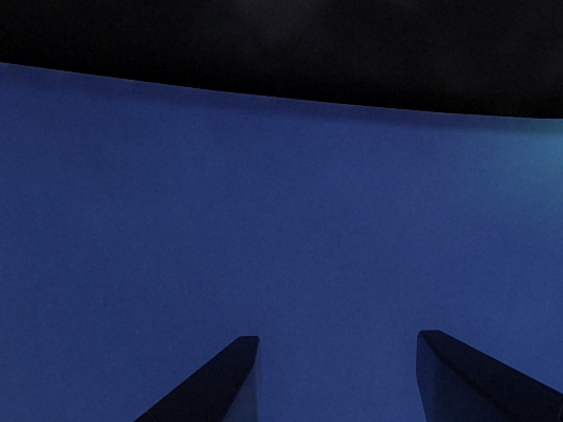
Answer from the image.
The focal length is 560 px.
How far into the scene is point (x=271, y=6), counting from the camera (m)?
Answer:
0.134
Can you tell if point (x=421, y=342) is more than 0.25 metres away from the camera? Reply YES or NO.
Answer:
NO
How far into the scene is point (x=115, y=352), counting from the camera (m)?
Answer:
0.146
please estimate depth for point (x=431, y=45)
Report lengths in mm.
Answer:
136
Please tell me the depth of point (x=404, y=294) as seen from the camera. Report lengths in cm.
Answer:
14.2
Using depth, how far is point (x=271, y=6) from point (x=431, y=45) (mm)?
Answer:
40
